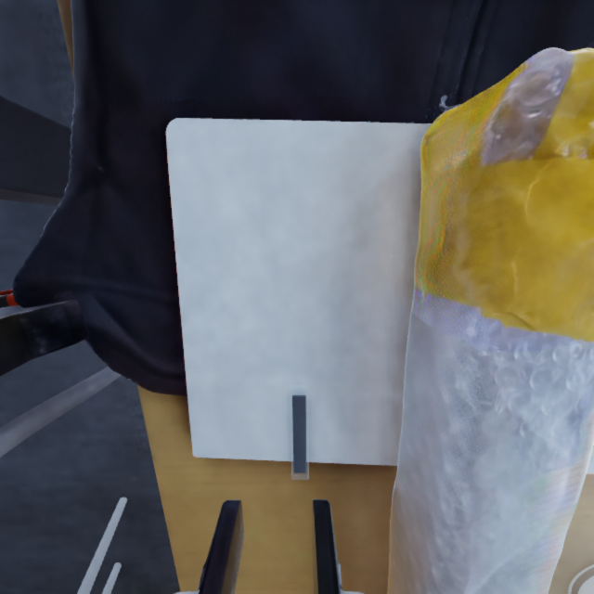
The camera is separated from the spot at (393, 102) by 13cm.
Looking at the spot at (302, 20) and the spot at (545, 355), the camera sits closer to the spot at (545, 355).
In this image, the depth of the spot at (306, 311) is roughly 15cm.
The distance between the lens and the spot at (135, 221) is 14cm.
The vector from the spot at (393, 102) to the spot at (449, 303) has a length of 10cm.
